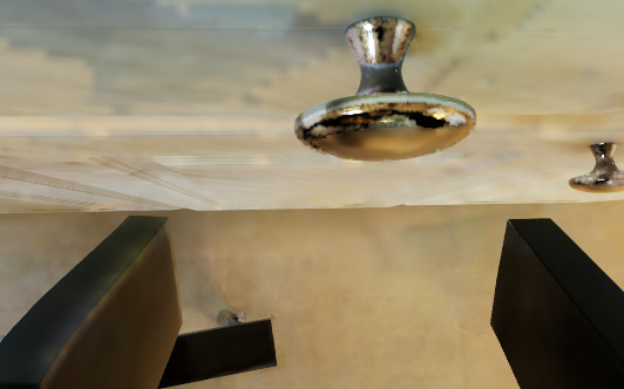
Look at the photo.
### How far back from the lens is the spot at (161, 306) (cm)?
7.3 centimeters.

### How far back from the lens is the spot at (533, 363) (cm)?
6.5 centimeters.

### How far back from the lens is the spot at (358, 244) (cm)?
86.0 centimeters.

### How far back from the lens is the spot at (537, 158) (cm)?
25.0 centimeters.

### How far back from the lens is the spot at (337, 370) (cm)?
84.1 centimeters.

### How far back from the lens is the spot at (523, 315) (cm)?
6.9 centimeters.

